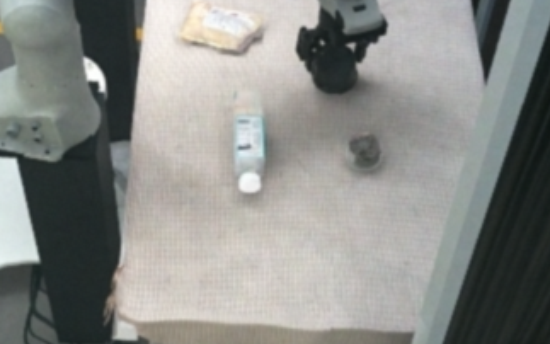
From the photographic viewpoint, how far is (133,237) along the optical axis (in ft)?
5.719

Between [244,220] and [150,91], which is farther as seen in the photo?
[150,91]

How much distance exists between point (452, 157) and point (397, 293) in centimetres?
29.3

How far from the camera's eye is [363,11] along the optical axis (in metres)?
1.746

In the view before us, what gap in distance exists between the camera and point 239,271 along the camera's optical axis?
1715 mm

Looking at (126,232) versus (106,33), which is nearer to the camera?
(126,232)

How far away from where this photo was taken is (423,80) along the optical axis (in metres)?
1.978

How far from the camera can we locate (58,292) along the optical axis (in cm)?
221.2

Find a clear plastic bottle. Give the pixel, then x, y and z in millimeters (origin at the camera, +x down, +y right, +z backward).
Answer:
[251,150], at (-35, -39, -1797)

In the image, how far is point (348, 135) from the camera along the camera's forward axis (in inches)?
74.52

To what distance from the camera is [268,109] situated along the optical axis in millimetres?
1921

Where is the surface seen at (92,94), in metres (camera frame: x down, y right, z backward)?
(-0.137, -0.321, -1.910)

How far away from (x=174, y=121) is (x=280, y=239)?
300 mm

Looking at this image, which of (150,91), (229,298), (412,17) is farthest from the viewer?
(412,17)

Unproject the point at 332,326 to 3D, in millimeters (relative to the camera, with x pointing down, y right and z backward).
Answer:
(234, 88, -1665)

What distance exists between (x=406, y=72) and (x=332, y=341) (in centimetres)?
55.1

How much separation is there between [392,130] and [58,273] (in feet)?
2.410

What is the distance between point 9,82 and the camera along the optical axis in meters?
1.790
